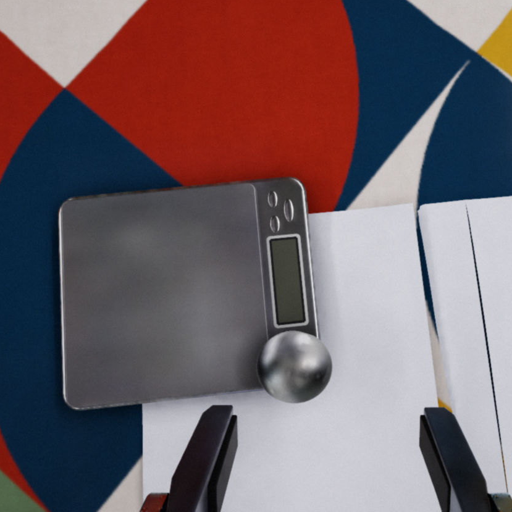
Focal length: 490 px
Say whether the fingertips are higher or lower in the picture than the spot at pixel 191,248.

lower

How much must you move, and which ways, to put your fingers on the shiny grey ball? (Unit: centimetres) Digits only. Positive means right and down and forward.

-1.6, -0.3, +4.6

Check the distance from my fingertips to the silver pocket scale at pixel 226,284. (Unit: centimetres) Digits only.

9.8

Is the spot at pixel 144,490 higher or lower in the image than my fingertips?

lower

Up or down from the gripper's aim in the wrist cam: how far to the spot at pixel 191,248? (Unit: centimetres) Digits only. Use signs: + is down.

-4.4

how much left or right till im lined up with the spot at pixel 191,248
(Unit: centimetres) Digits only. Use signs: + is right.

-6.6

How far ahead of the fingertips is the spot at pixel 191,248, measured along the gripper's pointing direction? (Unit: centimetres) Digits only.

8.5

